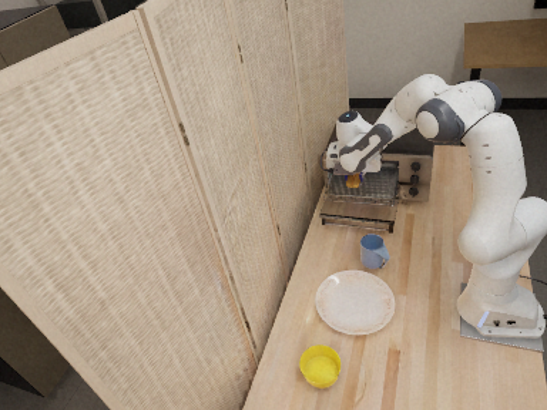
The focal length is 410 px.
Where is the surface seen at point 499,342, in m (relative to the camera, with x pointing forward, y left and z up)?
(1.198, -0.640, -0.390)

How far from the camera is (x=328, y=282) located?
1.442 metres

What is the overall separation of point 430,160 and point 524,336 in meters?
0.663

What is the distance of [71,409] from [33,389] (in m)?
0.218

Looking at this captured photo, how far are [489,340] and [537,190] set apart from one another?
1.956 m

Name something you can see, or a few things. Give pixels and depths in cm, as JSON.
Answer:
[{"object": "white plate", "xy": [341, 302], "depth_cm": 138.8}, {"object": "yellow bowl", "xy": [328, 366], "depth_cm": 122.5}, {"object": "blue cup", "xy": [371, 245], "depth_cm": 150.4}]

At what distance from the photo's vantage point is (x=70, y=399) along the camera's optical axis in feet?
6.935

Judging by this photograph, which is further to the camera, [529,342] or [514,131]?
[529,342]

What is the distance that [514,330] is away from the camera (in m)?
1.198

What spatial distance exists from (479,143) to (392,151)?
2.194ft

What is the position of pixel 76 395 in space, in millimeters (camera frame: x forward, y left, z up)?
(2128, 1034, -997)

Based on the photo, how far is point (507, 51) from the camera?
8.863 ft

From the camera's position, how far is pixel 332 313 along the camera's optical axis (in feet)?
4.454

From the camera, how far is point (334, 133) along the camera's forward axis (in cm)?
178.5

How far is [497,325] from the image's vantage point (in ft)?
3.903

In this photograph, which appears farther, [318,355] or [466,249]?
[318,355]

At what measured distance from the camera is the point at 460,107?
968 mm

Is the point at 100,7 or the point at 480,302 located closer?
the point at 480,302
